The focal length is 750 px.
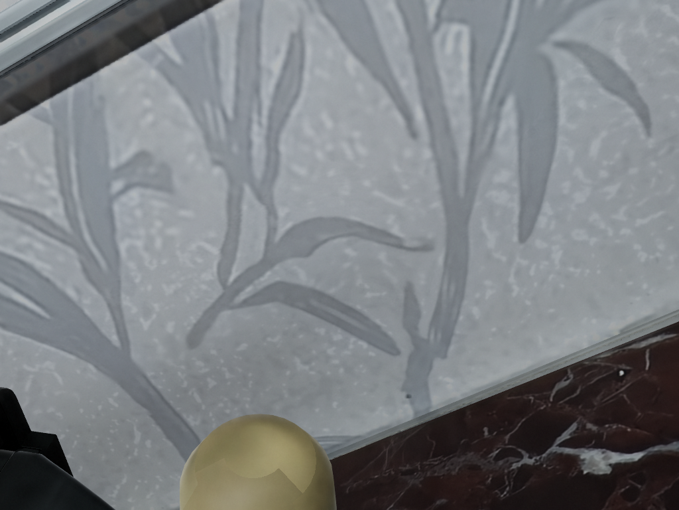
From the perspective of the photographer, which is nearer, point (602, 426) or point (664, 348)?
point (602, 426)

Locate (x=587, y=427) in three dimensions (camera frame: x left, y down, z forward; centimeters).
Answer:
(-16.4, 11.4, 49.5)

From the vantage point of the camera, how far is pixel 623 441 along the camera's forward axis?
1.541 feet

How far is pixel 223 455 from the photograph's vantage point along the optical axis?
9.8cm

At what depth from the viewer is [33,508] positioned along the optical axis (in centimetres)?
15.7

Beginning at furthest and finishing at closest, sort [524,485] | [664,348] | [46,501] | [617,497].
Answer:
[664,348] > [524,485] > [617,497] > [46,501]

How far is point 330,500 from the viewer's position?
0.330 ft

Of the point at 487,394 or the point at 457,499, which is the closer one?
the point at 457,499

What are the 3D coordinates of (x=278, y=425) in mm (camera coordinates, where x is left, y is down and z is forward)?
(8, 24, 103)

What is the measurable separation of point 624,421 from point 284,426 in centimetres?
43.4

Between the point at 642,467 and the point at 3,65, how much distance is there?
1.514 feet

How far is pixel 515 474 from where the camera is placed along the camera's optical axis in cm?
49.1

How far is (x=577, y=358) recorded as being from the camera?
1.968ft

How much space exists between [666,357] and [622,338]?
7.5cm

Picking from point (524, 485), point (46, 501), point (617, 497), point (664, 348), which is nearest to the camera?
point (46, 501)

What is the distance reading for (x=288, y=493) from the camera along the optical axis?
0.313 ft

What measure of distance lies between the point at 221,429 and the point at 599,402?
1.495 ft

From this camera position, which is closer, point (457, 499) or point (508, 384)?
point (457, 499)

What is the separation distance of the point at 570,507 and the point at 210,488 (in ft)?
1.32

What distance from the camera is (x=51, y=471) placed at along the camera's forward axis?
0.539 feet

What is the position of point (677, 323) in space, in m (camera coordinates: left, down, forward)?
(-0.242, 0.049, 0.536)

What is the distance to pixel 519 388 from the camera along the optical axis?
1.843 ft

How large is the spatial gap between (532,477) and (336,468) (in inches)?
6.60
